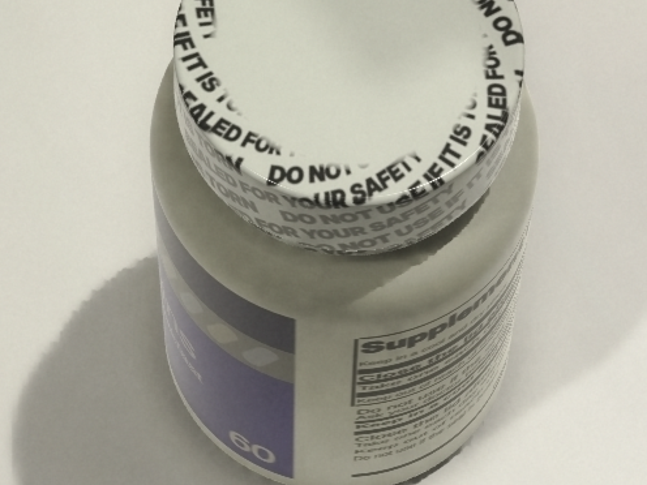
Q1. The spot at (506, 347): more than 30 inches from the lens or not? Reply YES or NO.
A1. NO

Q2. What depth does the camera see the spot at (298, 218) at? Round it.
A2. 14 inches

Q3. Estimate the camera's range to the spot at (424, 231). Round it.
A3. 14 inches

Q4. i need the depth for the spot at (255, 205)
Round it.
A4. 14 inches

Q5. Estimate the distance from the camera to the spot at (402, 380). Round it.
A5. 16 inches

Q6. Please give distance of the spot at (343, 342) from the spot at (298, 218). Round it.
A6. 1 inch

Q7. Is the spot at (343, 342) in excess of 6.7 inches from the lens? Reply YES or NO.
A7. YES

